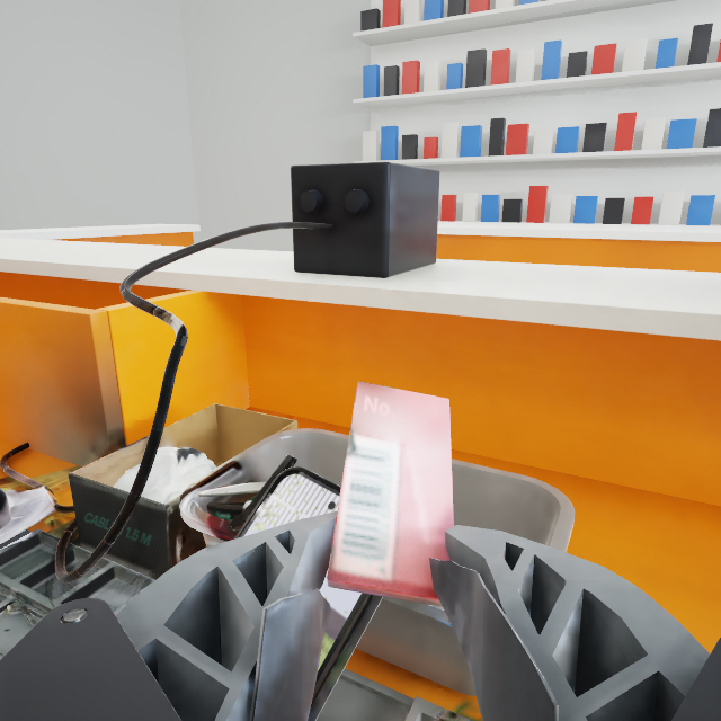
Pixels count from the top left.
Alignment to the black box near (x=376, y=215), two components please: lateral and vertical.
left by 12 millimeters, then up by 111 millimeters
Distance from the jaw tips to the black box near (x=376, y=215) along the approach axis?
roughly 402 millimeters
